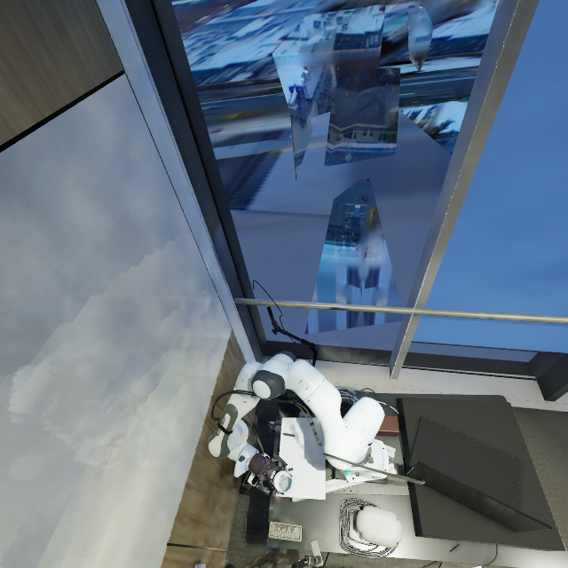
Is the black box at [466, 414] nearer the camera than pixel [161, 206] is? Write 1 for yes and 0 for no. -> 0
How far is it from pixel [23, 376] over to the round metal can at [281, 476]? Reply in plain English. -> roughly 0.99 metres
Estimate depth: the rectangular block at [274, 527]. Reply in plain English. -> About 1.19 metres.
What is the depth value of the round metal can at [281, 476]? Reply in plain English. -> Estimated at 1.22 metres.
Which of these is closer to the viewer: pixel [238, 488] or pixel [14, 540]? Reply in plain English. -> Pixel [14, 540], by the look of it.
How far back from the lens is pixel [182, 529]? Reply in plain English. -> Roughly 1.23 metres from the viewpoint.
